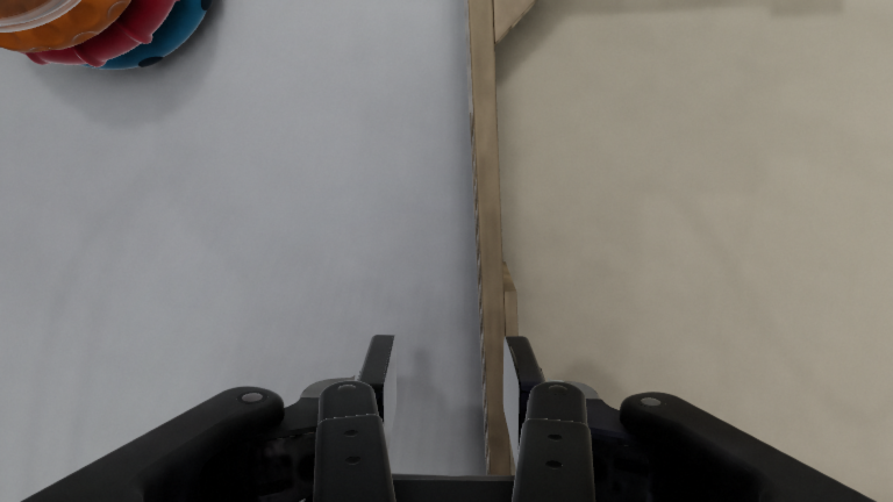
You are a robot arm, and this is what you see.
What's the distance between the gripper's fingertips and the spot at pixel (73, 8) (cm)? 17.2 cm
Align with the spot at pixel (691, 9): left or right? Right
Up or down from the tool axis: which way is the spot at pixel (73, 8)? Up
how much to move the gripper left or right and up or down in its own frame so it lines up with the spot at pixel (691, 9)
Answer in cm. Right: 10.5 cm, up: 12.2 cm
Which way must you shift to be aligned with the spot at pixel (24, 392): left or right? Left
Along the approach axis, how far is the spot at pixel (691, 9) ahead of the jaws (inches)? 4.7 in
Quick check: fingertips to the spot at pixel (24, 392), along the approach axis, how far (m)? 0.129 m
